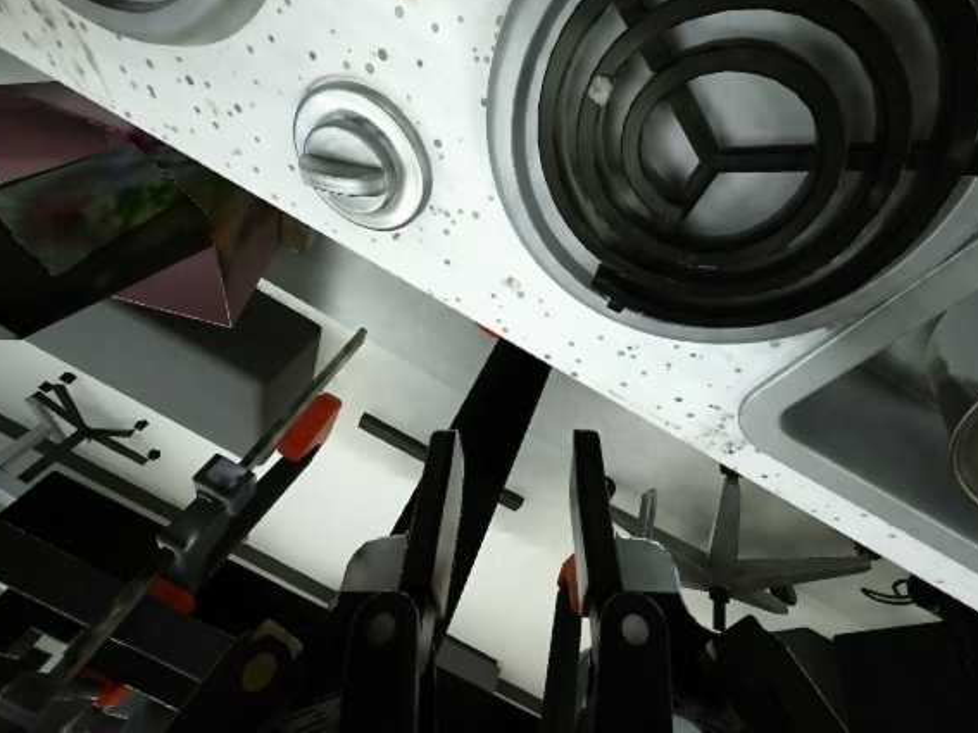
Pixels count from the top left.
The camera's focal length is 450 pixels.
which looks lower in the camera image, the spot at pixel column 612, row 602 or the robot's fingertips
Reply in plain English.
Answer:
The spot at pixel column 612, row 602 is lower in the camera image.
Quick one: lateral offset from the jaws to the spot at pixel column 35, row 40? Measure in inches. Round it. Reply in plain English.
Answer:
The lateral offset of the spot at pixel column 35, row 40 from the gripper fingertips is 8 in left.
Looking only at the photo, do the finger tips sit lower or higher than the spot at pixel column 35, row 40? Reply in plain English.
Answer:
The finger tips are lower in the photo.
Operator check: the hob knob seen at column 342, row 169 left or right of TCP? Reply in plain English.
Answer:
The side of the gripper that the hob knob seen at column 342, row 169 is on is the left.
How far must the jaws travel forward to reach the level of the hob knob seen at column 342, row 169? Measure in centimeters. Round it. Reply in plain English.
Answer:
The approach depth from the fingertips to the hob knob seen at column 342, row 169 is about 8 cm.
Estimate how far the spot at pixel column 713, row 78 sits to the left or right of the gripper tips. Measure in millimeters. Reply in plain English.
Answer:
The horizontal offset in the image from the tool tip to the spot at pixel column 713, row 78 is 50 mm right.
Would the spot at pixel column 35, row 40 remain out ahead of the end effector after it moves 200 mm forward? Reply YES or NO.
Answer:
NO
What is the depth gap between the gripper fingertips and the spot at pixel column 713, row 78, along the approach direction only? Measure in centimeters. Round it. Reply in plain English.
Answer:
The approach-axis offset between the TCP and the spot at pixel column 713, row 78 is 5 cm.
